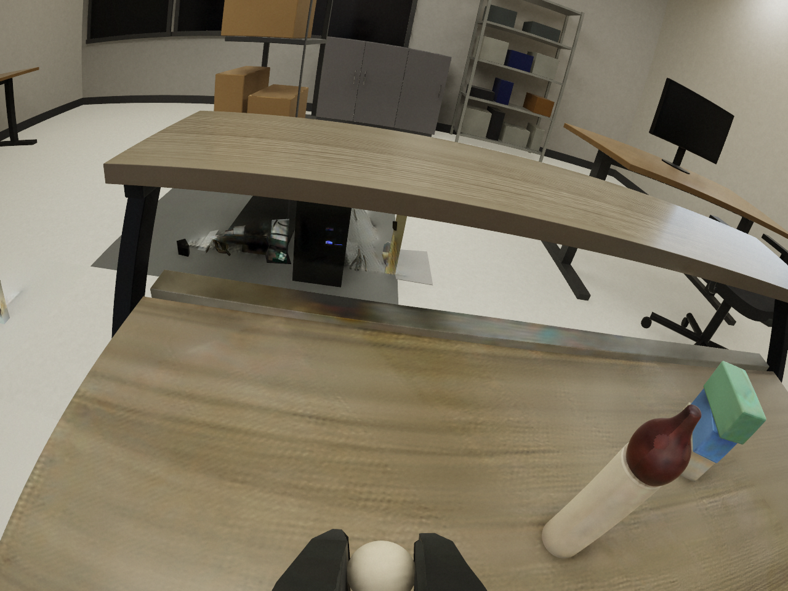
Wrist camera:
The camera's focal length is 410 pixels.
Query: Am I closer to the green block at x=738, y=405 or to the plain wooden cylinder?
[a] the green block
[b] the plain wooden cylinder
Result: b
